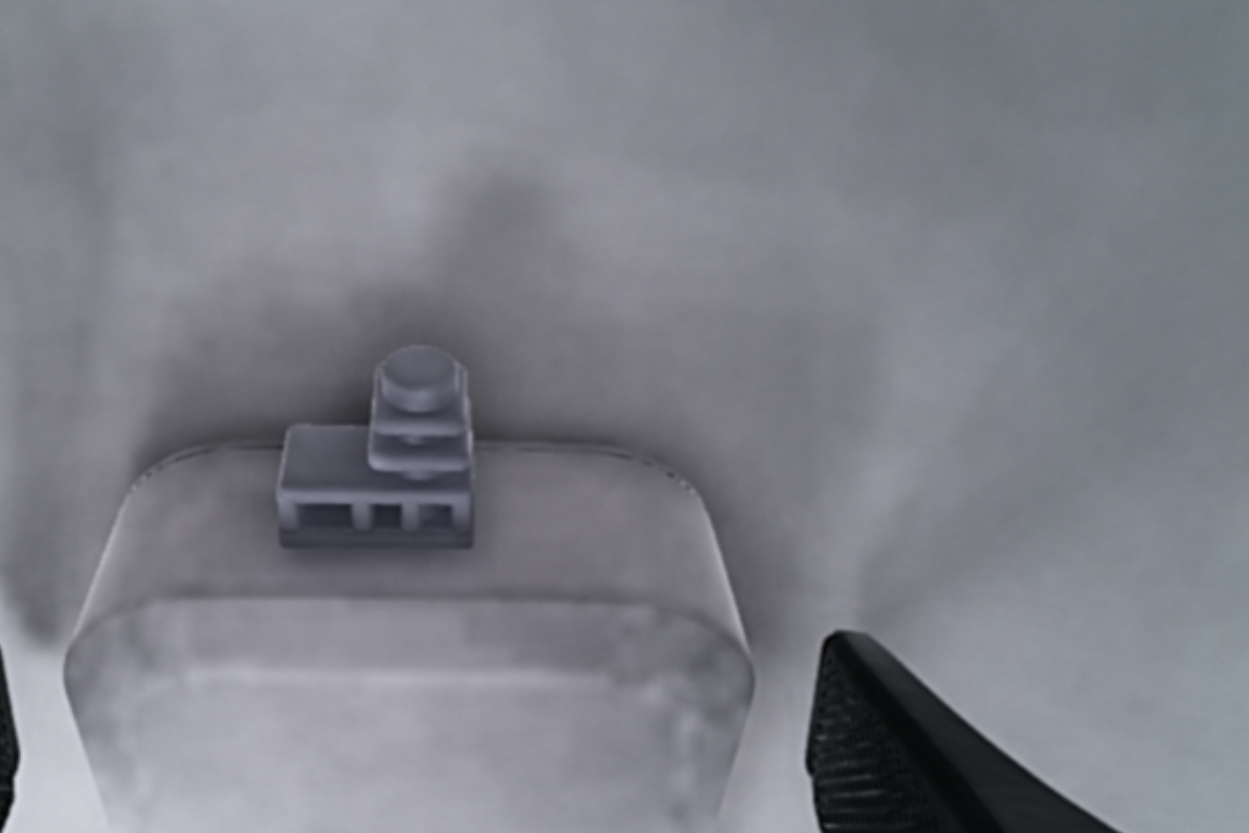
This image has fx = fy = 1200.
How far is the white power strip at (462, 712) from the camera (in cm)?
12.1
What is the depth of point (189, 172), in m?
0.111
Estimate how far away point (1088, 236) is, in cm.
11.5
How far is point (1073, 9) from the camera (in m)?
0.101
